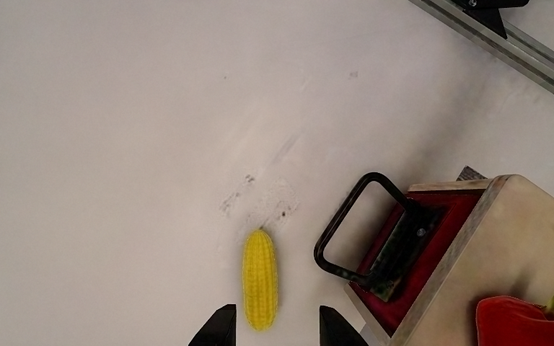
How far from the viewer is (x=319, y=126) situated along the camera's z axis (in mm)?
240

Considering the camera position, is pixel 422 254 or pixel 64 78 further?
pixel 64 78

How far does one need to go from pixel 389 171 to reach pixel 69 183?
355mm

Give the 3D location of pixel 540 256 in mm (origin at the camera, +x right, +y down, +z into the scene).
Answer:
(160, 51, 128)

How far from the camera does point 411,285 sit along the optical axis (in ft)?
0.50

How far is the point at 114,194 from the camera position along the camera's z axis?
0.23 meters

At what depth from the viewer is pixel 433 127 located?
24.2 centimetres

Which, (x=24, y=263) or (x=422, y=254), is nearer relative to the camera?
(x=422, y=254)

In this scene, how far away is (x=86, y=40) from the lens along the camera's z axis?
0.801 ft

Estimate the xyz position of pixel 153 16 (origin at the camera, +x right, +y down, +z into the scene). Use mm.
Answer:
(-146, -184, 248)

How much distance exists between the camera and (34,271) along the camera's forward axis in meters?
0.22

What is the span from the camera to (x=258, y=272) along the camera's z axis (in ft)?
0.64

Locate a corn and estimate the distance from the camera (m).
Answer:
[258,277], 0.193 m

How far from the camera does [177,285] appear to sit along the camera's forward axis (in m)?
0.22

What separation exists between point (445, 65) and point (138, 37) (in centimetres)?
36.2

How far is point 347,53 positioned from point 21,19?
15.10 inches

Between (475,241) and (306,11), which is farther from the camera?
(306,11)

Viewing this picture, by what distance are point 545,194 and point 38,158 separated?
0.44 meters
